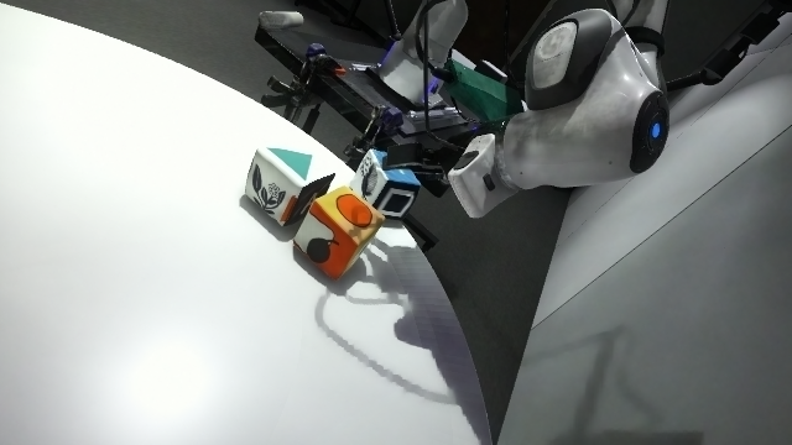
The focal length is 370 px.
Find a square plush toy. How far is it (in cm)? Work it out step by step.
Location: (339, 213)
Opposite edges: (311, 260), (361, 198)
Apparent size = sqrt((361 - 311)^2 + (260 - 198)^2) = 80 px
True size ≈ 10.3 cm
Depth = focal length * true size / apparent size = 370 * 10.3 / 80 = 47.6 cm
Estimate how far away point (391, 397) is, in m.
0.390
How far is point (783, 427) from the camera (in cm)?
57.3
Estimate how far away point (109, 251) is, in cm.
34.9
